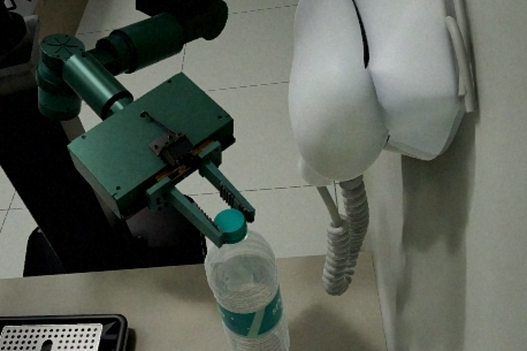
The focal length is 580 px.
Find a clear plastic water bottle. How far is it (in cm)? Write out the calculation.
Location: (250, 329)
Edge pixels: (219, 311), (280, 291)
Size in pixels = sqrt((280 - 219)^2 + (311 - 291)^2) = 64 px
Actual size ≈ 7.1 cm
Depth = focal length * actual size / size in pixels = 580 * 7.1 / 64 = 64.3 cm
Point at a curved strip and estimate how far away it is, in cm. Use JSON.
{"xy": [460, 35], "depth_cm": 27.8}
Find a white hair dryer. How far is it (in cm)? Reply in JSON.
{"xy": [318, 78], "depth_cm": 31.3}
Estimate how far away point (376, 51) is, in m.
0.303
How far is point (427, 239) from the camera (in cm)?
42.6
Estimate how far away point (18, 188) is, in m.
1.101
